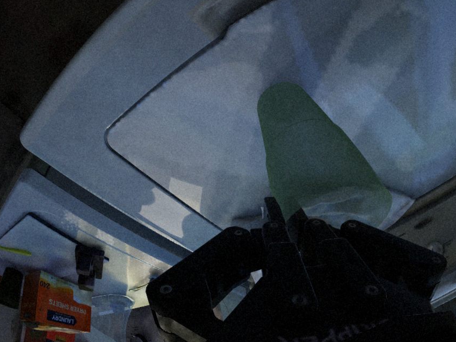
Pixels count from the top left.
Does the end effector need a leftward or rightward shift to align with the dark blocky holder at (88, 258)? Looks like left.
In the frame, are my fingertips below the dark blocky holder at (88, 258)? No.
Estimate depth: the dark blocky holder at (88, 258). Roughly 42.1 cm from the viewpoint.
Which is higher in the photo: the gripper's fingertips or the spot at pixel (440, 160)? The spot at pixel (440, 160) is higher in the photo.
